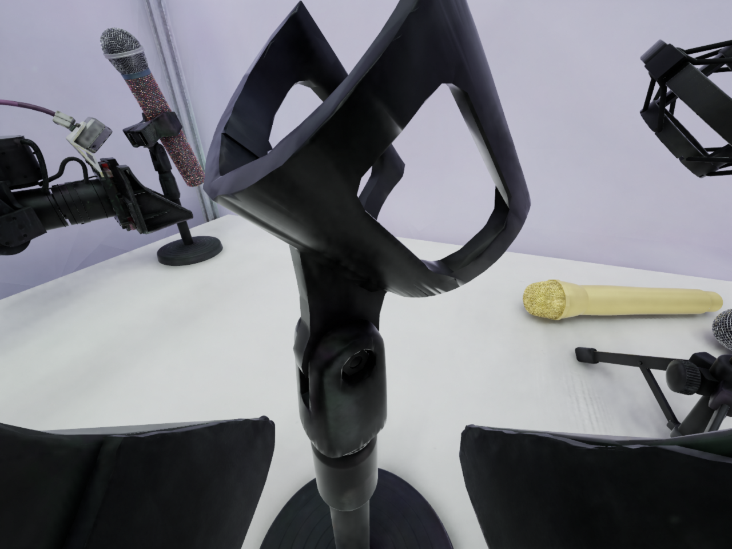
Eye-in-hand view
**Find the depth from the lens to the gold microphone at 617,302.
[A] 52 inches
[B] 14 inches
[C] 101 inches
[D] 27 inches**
[B] 14 inches

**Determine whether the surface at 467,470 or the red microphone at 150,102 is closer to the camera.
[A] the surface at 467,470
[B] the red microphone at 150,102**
[A] the surface at 467,470

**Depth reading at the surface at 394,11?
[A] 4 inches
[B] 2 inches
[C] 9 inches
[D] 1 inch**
[D] 1 inch

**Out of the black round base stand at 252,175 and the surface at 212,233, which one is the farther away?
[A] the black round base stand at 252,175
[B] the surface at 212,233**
[B] the surface at 212,233

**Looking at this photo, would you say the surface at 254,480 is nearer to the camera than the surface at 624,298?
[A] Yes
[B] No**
[A] Yes

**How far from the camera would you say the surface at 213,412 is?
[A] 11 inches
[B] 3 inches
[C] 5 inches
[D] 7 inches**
[A] 11 inches

